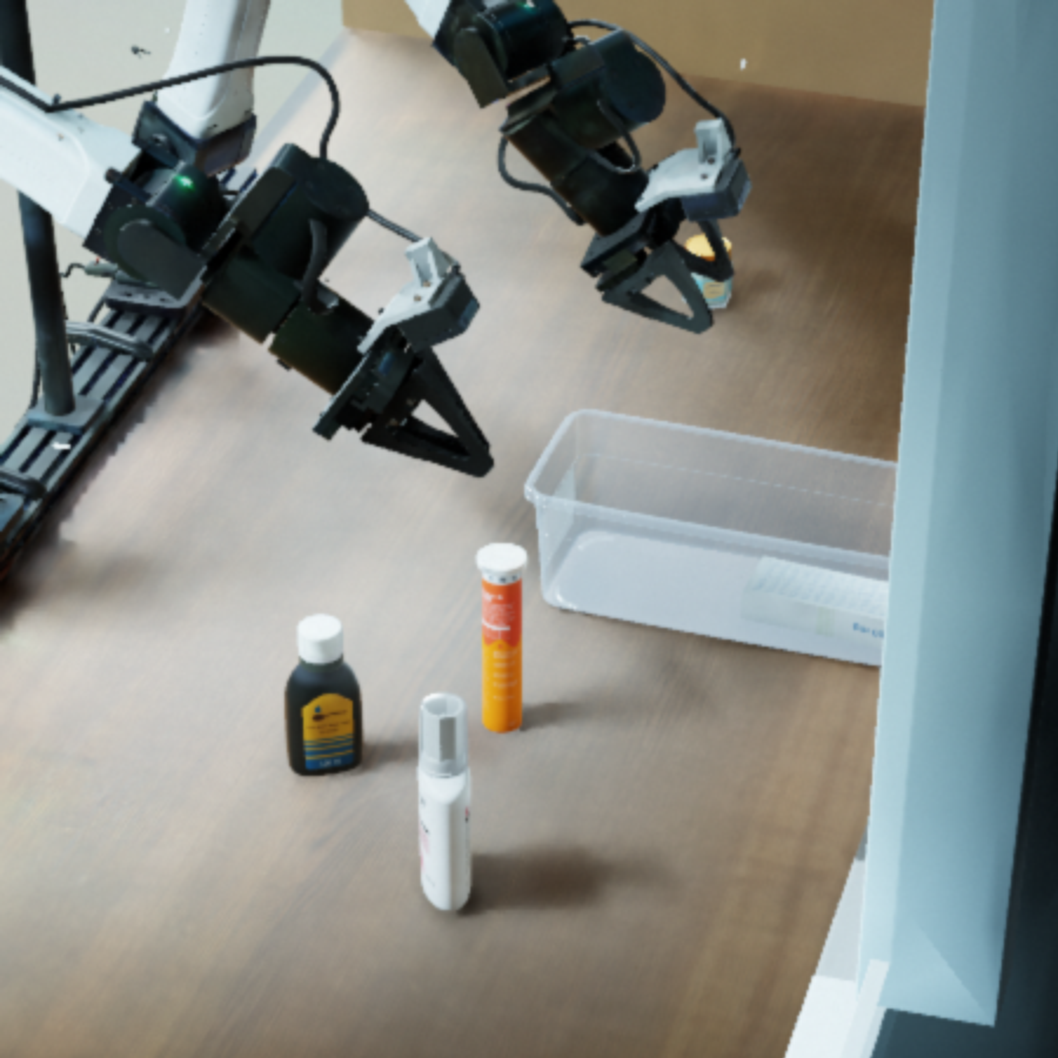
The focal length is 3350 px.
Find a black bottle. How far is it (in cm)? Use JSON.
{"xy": [332, 746], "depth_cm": 226.5}
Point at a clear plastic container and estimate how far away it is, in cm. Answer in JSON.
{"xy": [682, 551], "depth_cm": 238.6}
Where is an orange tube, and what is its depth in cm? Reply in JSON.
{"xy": [506, 647], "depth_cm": 228.6}
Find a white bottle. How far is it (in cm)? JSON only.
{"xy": [450, 847], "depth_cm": 213.1}
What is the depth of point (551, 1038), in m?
2.074
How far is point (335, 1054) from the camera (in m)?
2.053
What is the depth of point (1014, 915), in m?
1.540
